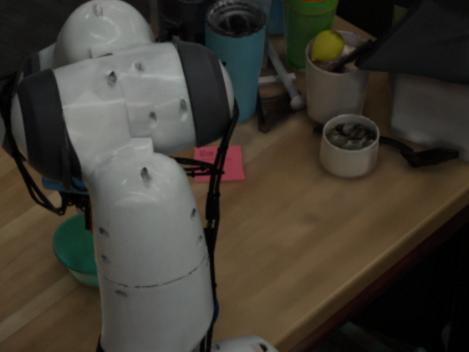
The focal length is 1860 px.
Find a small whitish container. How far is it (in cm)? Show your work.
Position in the image: (343, 165)
Endpoints: (345, 178), (353, 114)
Apparent span = sqrt((353 - 345)^2 + (178 - 114)^2) = 64 px
Actual span ≈ 9.7 cm
Depth = focal length * actual span / apparent span = 1860 * 9.7 / 64 = 281.9 cm
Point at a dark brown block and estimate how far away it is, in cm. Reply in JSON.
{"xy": [282, 111], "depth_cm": 281.1}
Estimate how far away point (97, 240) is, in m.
1.78
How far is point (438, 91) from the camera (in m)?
2.69
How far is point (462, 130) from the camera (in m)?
2.71
